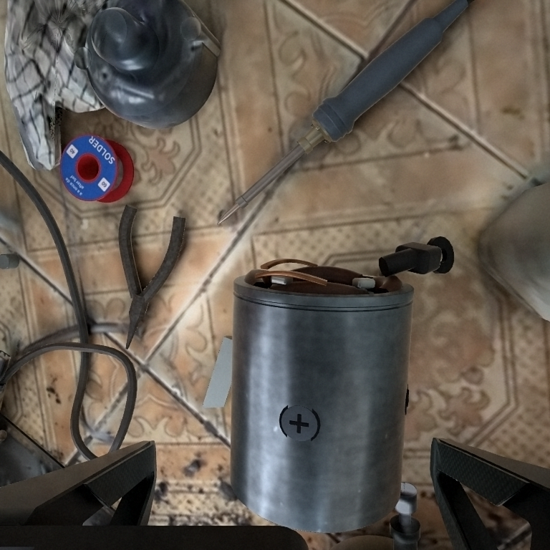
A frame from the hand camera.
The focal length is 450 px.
Along the camera's viewing axis, the dark grey end cap at (141,46) is 301 mm out.
From the camera's viewpoint, the closer of the grey motor housing at (300,420) and the dark grey cord at (45,214) is the grey motor housing.
The distance from the camera to the point at (273,398) comes out to 186 mm.
The blue grey soldering iron at (403,50) is at a depth of 297 mm.
